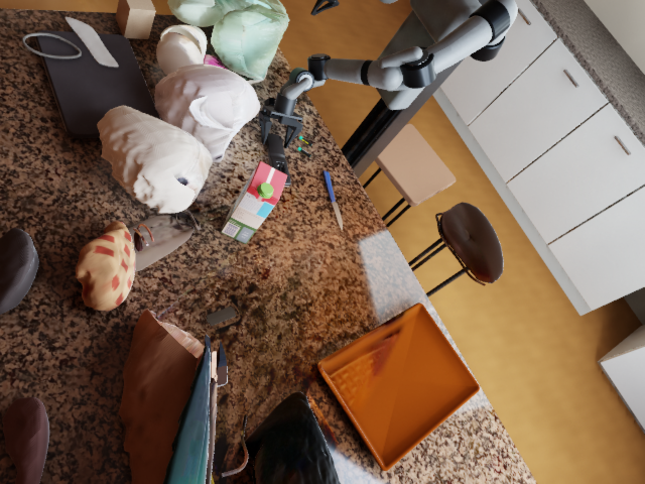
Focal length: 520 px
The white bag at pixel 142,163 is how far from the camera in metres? Roughly 1.11 m
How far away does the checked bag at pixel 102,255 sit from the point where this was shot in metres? Roughly 1.00 m
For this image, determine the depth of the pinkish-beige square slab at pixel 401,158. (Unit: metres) Roughly 2.28 m
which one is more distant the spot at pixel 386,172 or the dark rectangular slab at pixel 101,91 The spot at pixel 386,172
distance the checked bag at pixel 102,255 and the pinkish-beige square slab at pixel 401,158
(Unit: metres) Roughly 1.55 m
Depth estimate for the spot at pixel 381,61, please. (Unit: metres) Roughly 1.31 m
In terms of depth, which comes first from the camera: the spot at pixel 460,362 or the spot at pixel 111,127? The spot at pixel 111,127
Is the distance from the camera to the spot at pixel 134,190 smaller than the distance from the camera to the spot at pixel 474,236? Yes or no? Yes
